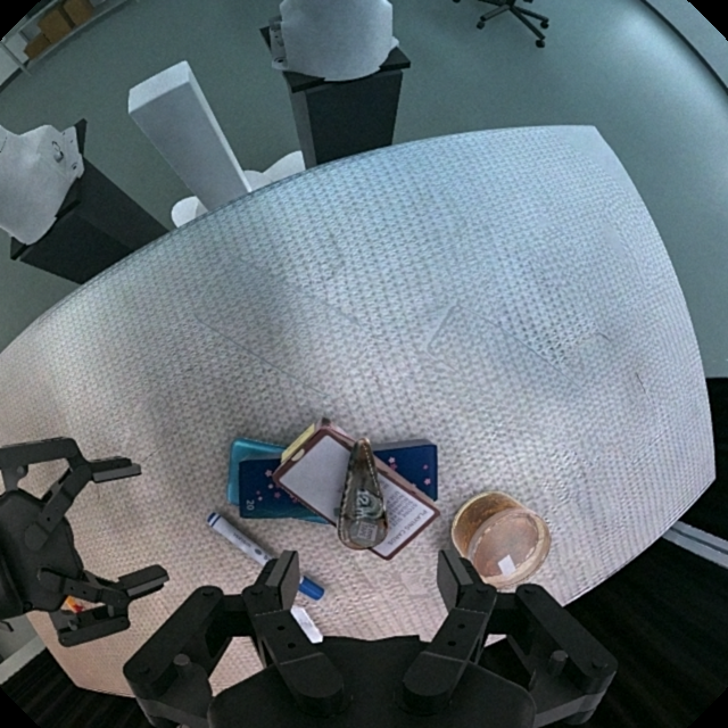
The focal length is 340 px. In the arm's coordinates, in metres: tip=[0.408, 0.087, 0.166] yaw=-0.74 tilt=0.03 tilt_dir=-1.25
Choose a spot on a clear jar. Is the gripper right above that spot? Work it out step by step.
Clear jar: pixel (463, 523)
Going straight down, the gripper lands at: (364, 513)
Offset right in the picture: about 0.093 m
Offset up in the picture: about -0.040 m
Picture right, in the arm's axes = (cos(yaw), sin(yaw)) = (cos(-0.74), sin(-0.74)) = (0.738, -0.674)
Picture up, in the arm's axes = (-sin(yaw), cos(yaw)) = (0.674, 0.738)
Move = offset right * picture right + offset up * picture up = 0.093 * (0.738, -0.674) + (-0.040) * (0.674, 0.738) = (0.042, -0.092) m
Goal = tip + move = (0.408, 0.087) + (0.042, -0.092) = (0.450, -0.005) m
Length of the move = sqrt(0.042^2 + (-0.092)^2) = 0.101 m
Lined up (within 0.02 m)? 0.101 >= 0.02, so no
